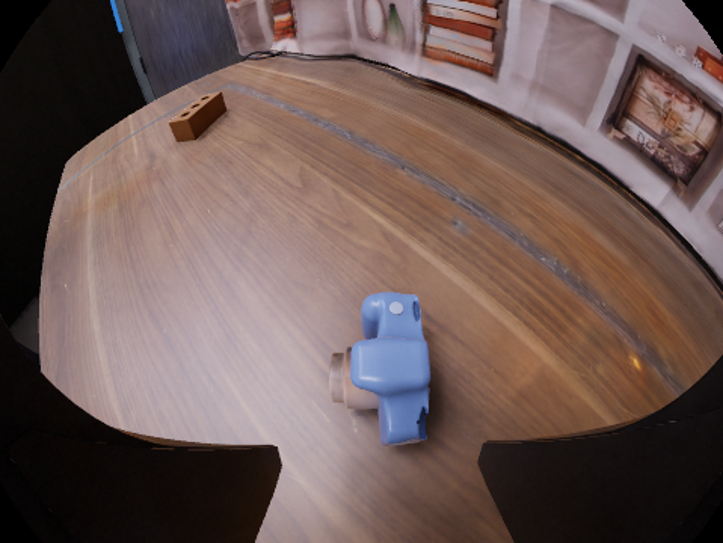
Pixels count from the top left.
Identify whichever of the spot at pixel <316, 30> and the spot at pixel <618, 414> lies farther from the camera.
the spot at pixel <316, 30>
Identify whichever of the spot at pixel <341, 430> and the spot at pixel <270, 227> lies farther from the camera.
the spot at pixel <270, 227>
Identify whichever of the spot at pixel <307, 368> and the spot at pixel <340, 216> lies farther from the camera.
the spot at pixel <340, 216>
